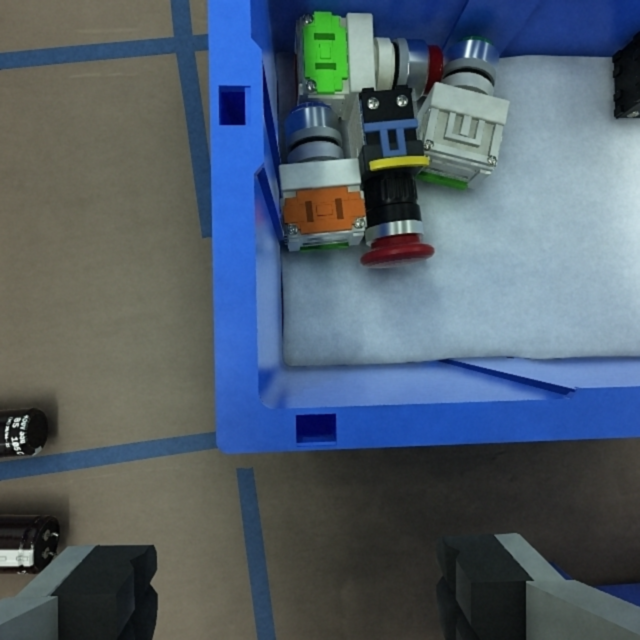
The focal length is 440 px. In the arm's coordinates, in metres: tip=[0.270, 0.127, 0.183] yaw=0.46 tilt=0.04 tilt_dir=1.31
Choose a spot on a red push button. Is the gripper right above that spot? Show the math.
Red push button: pixel (380, 113)
Spot straight below the gripper: (295, 405)
Offset right in the picture ≈ 0.041 m
Offset up in the picture ≈ 0.145 m
Picture right, in the arm's axes = (cos(yaw), sin(yaw)) = (cos(0.46), sin(0.46)) = (0.896, 0.444)
Picture up, in the arm's axes = (-sin(yaw), cos(yaw)) = (-0.444, 0.896)
Move = offset right × picture right + offset up × picture up = 0.041 × (0.896, 0.444) + 0.145 × (-0.444, 0.896) = (-0.028, 0.148) m
New position = tip + move = (0.270, 0.127) + (-0.028, 0.148) = (0.242, 0.275) m
Length of the move = √((-0.028)² + 0.148²) = 0.151 m
Lined up (within 0.02 m)? 0.151 ≥ 0.02, so no
